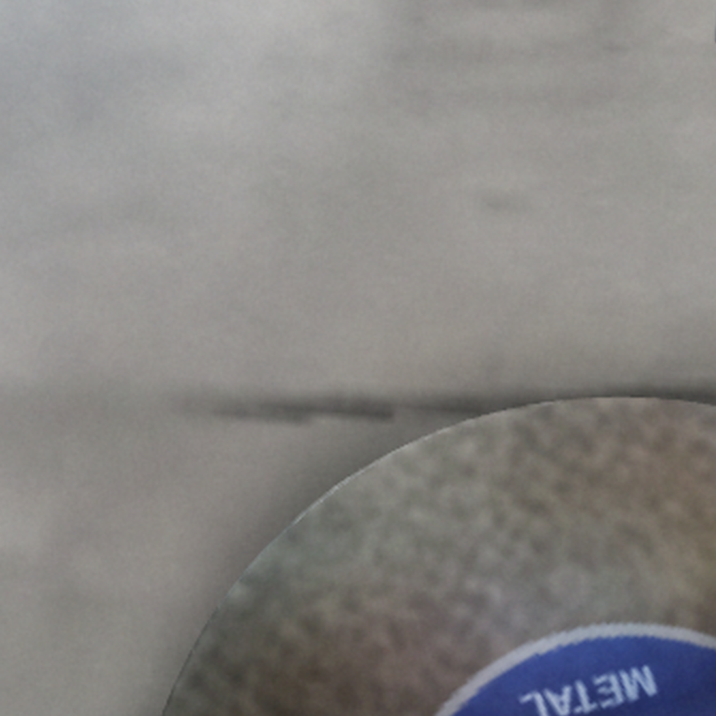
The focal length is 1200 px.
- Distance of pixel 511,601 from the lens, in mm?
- ~122 mm
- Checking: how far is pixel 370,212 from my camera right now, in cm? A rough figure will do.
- ~16 cm
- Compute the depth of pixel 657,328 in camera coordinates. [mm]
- ~156 mm
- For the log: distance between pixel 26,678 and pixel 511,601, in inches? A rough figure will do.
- ~2 in
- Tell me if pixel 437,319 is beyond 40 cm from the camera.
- no
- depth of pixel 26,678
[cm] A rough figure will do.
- ~14 cm
